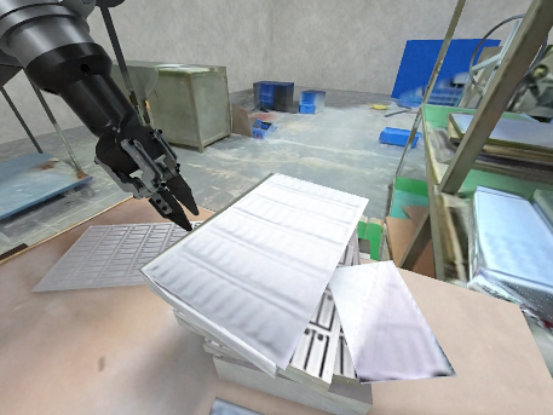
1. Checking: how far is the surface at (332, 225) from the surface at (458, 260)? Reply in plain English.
0.334 meters or so.
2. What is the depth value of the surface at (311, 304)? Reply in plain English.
I'd estimate 0.145 meters.
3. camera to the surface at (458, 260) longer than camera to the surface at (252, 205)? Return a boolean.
true
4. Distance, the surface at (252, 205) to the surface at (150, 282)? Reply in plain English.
It's about 0.114 meters.
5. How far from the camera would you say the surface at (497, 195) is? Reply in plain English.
0.476 meters, roughly.
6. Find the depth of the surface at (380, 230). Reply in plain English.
Around 1.339 meters.
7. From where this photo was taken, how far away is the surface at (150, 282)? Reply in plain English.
I'd say 0.170 meters.
